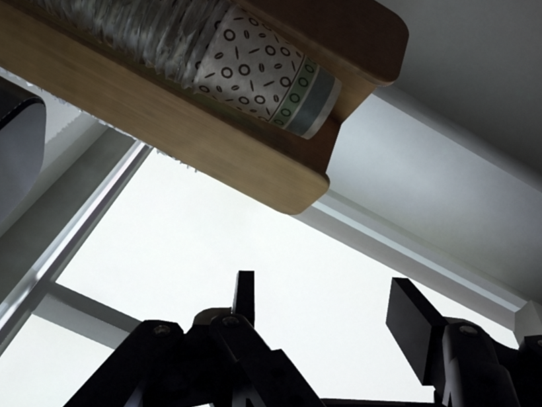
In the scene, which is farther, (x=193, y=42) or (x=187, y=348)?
(x=193, y=42)

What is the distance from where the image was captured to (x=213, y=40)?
1.058ft

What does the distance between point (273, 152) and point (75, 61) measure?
0.187m

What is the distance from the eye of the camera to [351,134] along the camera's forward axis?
1828 millimetres

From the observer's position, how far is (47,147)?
988mm

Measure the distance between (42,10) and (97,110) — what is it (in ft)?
0.322

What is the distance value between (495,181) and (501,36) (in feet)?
1.982

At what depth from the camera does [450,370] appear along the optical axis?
102 millimetres

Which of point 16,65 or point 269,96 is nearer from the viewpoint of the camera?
point 269,96

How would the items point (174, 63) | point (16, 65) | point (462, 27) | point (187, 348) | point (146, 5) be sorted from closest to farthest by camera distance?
1. point (187, 348)
2. point (146, 5)
3. point (174, 63)
4. point (16, 65)
5. point (462, 27)

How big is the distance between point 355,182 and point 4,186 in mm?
1739

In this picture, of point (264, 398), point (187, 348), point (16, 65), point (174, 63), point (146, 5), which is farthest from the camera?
point (16, 65)

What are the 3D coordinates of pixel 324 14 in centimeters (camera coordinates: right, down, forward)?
(4.6, -16.0, 35.6)

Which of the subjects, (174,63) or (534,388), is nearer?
(534,388)

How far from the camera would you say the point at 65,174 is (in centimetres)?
119.9

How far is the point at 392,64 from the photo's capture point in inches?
14.33

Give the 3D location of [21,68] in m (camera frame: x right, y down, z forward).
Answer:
(-0.236, -0.127, 0.384)

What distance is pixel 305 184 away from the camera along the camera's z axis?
39.2 cm

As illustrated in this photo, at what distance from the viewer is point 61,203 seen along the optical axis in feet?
3.690

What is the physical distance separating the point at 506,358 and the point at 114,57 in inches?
13.16

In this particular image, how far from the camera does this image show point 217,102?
1.341 feet

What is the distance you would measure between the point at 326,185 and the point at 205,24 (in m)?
0.170

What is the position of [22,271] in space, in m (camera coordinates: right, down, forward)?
(-0.579, 0.158, 0.948)
